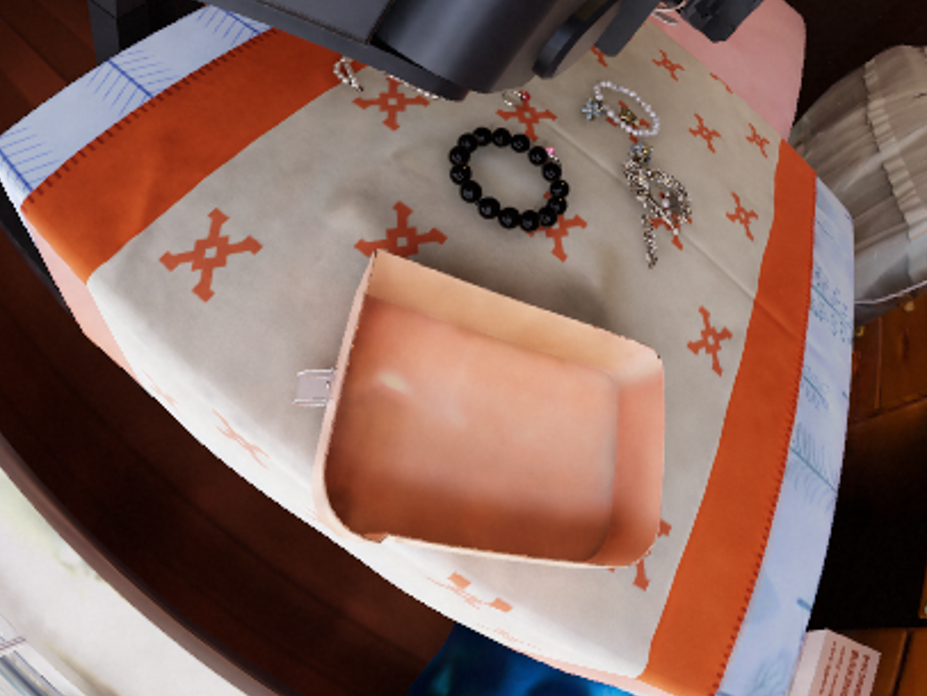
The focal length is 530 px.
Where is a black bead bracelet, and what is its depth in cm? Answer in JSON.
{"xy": [551, 174], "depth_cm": 37.6}
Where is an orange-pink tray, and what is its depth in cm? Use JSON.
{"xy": [517, 398], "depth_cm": 30.3}
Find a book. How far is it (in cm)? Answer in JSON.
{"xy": [845, 683], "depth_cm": 43.0}
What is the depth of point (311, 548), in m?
0.857
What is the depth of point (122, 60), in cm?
28.7
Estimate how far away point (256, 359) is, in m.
0.254
